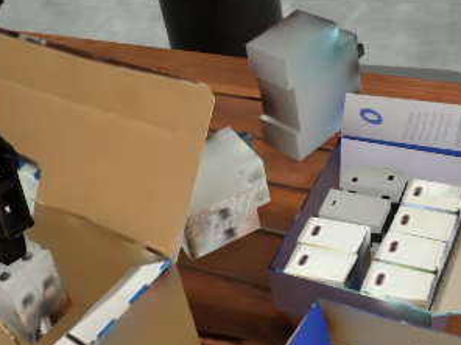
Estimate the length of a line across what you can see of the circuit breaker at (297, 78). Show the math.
Real size ≈ 10.9 cm
Edge pixels: (263, 142), (329, 20)
Size in the image = √((329 − 263)² + (142 − 20)²) = 139 px
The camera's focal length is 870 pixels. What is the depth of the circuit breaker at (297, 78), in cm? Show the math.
Depth = focal length × real size ÷ size in the image = 870 × 10.9 ÷ 139 = 68.2 cm
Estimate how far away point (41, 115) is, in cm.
53.7
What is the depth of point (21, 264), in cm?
55.0
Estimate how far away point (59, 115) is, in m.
0.528
